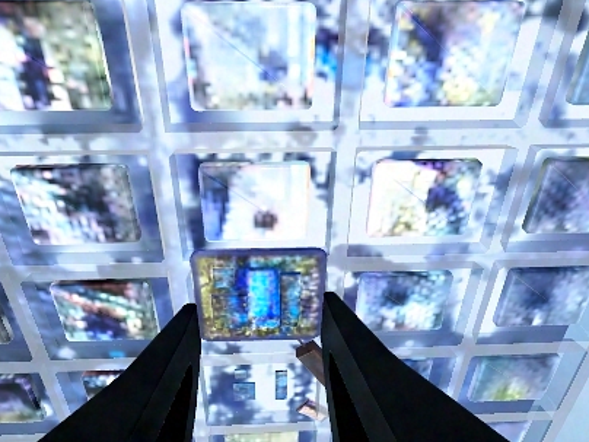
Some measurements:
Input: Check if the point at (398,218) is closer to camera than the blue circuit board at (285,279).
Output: No
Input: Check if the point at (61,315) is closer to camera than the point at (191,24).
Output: No
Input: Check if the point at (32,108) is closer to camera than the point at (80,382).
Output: Yes
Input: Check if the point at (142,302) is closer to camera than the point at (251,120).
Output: No
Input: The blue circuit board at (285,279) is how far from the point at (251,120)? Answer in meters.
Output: 0.045
